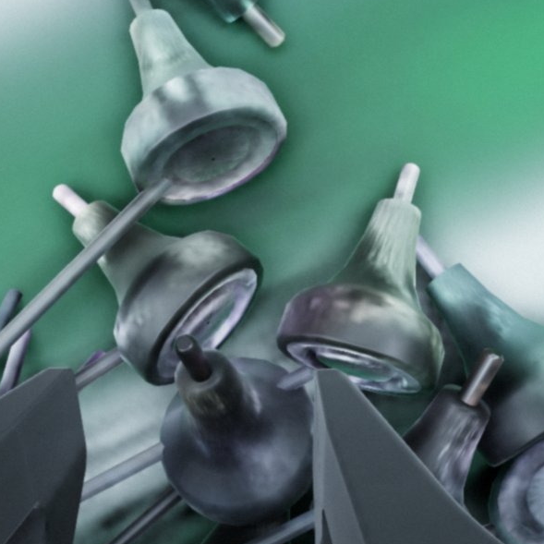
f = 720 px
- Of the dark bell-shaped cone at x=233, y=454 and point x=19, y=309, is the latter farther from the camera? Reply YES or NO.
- YES
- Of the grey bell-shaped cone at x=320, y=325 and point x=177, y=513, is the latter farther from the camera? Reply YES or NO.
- YES
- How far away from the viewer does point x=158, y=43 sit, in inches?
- 4.6 in
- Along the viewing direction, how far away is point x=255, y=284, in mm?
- 122 mm
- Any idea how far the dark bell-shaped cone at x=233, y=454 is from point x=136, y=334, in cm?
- 2.3 cm
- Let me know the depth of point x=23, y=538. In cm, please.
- 7.3 cm
